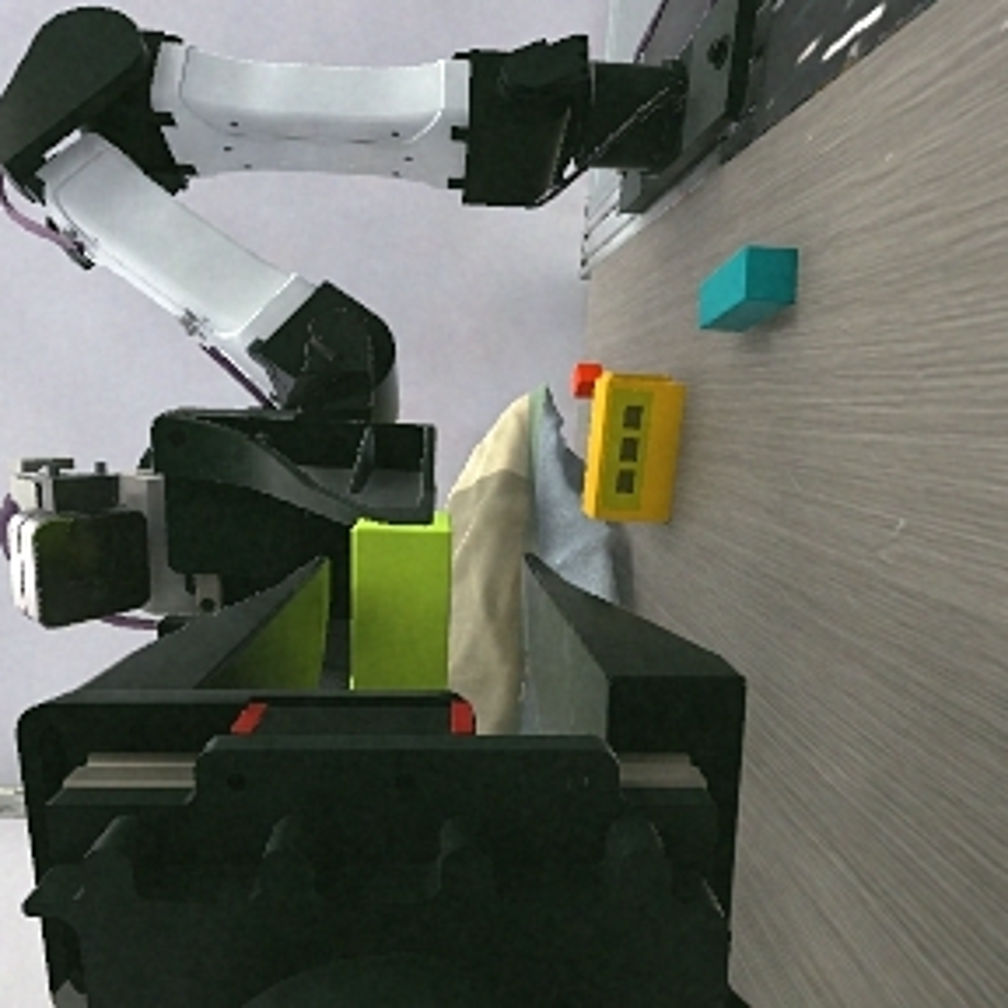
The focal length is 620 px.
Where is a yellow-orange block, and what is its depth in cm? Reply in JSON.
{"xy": [635, 453], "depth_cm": 42.0}
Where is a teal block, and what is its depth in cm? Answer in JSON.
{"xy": [733, 292], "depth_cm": 30.4}
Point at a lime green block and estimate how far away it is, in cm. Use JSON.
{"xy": [397, 589], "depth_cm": 15.1}
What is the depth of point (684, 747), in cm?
9.2
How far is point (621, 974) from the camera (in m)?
0.07
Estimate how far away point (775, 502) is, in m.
0.30
